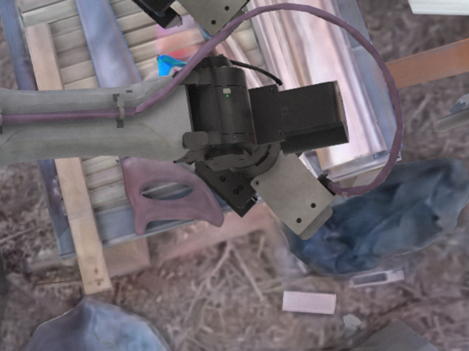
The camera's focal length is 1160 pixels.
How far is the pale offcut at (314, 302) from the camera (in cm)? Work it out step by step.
Real span ≈ 7.6 cm
Edge pixels: (282, 300), (335, 304)
Span in the image = √((335 - 282)² + (304 - 300)²) = 53 px
Depth = focal length × real span / span in the image = 1160 × 7.6 / 53 = 166.3 cm
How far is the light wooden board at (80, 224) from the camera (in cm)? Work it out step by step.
Real span ≈ 3.1 cm
Edge pixels: (70, 227), (96, 221)
Span in the image = √((96 - 70)² + (227 - 221)²) = 27 px
Depth = focal length × real span / span in the image = 1160 × 3.1 / 27 = 133.2 cm
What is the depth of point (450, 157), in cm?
159.5
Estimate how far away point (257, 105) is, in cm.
99.4
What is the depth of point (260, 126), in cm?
99.0
